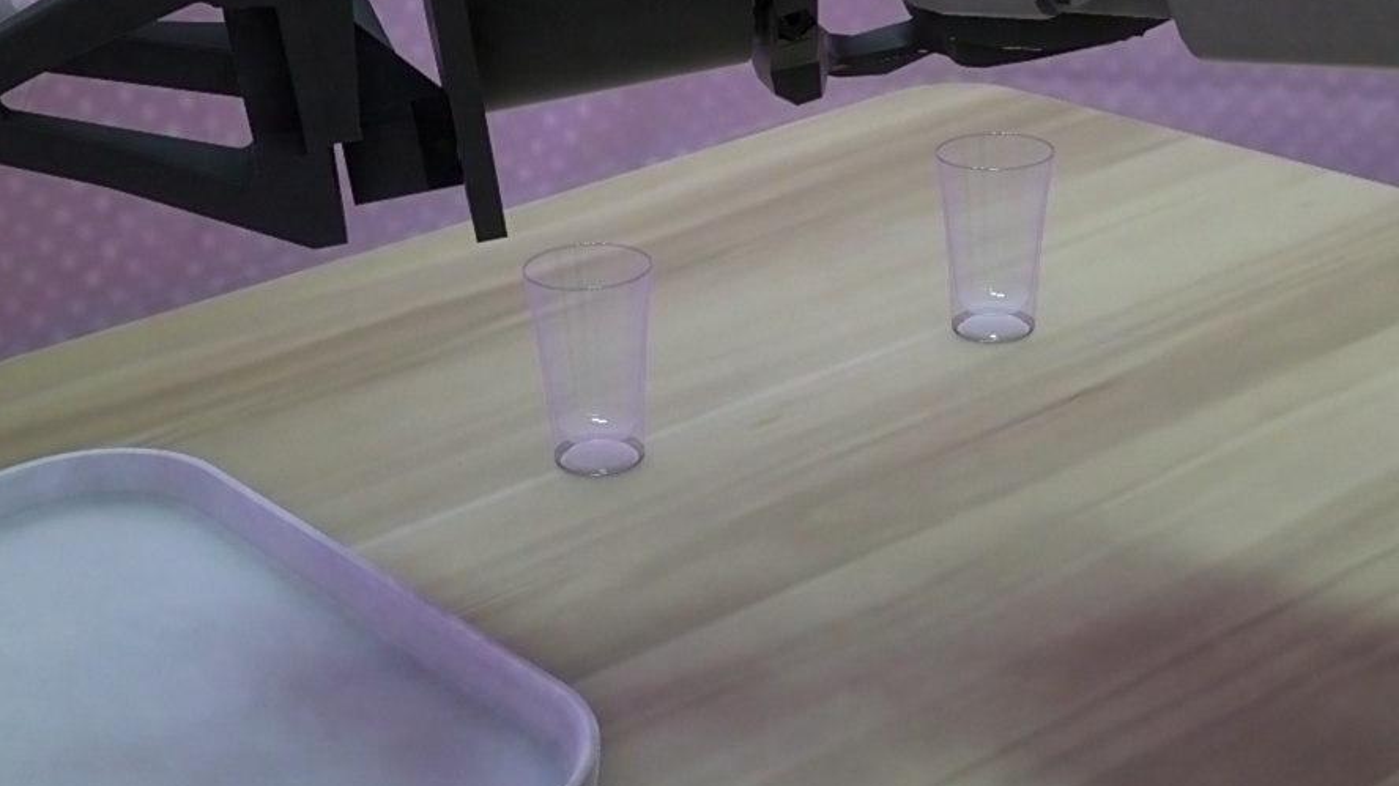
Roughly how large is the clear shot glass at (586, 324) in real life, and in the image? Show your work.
Actual size: about 6.1 cm
Edges: (586, 242), (586, 475)
Size in the image = 475 - 242 = 233 px
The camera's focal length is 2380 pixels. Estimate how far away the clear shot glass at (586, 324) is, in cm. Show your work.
Depth = focal length * actual size / size in the image = 2380 * 6.1 / 233 = 62.3 cm
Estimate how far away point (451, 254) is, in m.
0.779
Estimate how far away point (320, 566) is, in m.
0.558
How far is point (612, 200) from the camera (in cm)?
81.8
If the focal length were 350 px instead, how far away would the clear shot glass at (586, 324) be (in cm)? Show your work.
Depth = focal length * actual size / size in the image = 350 * 6.1 / 233 = 9.2 cm
